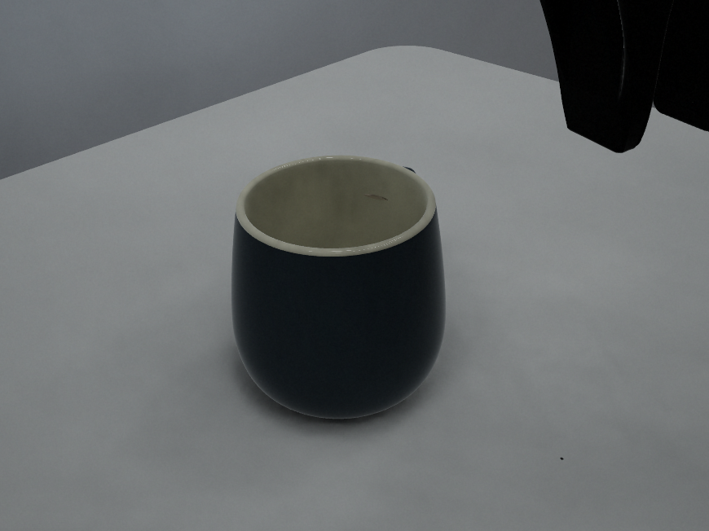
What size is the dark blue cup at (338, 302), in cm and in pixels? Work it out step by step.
Actual size: about 11.3 cm
Edges: (338, 155), (338, 418)
Size in the image = 418 - 155 = 263 px
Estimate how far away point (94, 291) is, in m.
0.408
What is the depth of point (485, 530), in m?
0.276
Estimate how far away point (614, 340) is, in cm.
36.4
